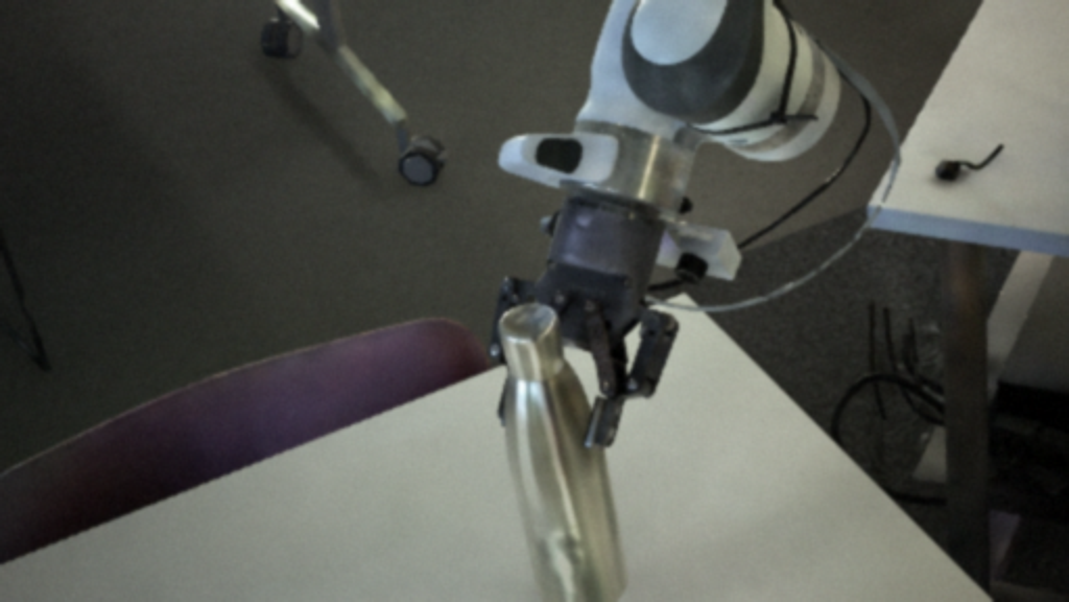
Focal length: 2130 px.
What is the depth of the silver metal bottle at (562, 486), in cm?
150.2
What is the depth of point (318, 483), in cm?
177.5
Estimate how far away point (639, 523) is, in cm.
168.1
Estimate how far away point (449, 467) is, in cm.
176.9
